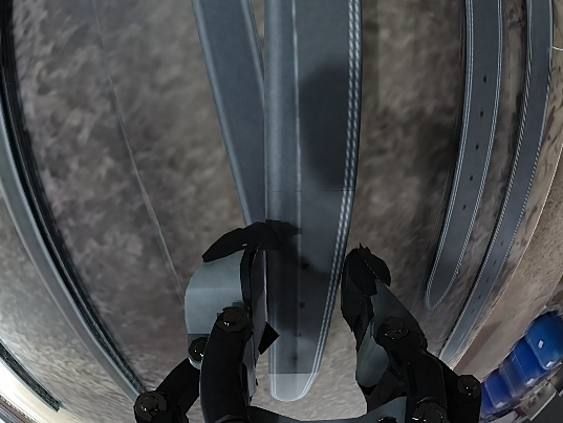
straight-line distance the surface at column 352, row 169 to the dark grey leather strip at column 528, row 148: 20 centimeters
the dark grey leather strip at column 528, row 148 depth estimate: 18 centimeters
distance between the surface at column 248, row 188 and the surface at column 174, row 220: 7 centimeters
